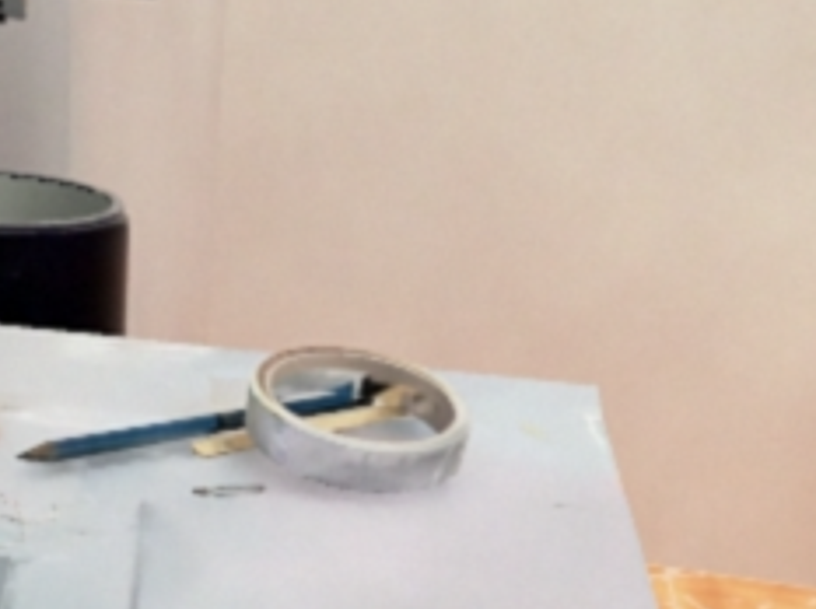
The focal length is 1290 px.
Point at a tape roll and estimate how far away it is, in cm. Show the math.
Pixel: (365, 470)
Opposite edges: (248, 402), (469, 439)
Size in the image = √((469 - 248)² + (439 - 402)²) = 224 px
Physical size ≈ 8.2 cm
Depth = focal length · physical size / size in the image = 1290 · 8.2 / 224 = 47.2 cm
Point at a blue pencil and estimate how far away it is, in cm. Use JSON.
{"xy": [173, 432], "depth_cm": 47.5}
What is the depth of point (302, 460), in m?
0.458
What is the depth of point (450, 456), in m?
0.472
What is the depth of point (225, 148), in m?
1.967
